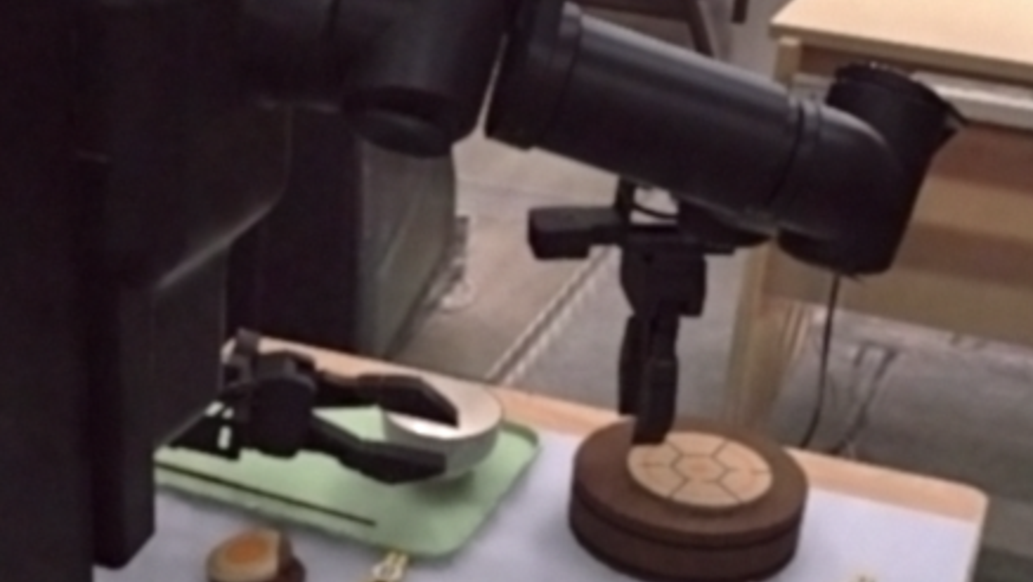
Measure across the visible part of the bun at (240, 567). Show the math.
Physical size ≈ 8.8 cm
Opposite edges: (205, 567), (304, 567)
Apparent size = 304 − 205 = 99 px
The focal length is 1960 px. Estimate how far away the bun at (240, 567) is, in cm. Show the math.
Distance = focal length × physical size / apparent size = 1960 × 8.8 / 99 = 174.2 cm
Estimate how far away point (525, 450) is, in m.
1.90
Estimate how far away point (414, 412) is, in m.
1.71
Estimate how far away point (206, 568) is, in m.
1.69
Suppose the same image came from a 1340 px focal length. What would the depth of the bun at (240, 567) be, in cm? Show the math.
Distance = focal length × physical size / apparent size = 1340 × 8.8 / 99 = 119.1 cm
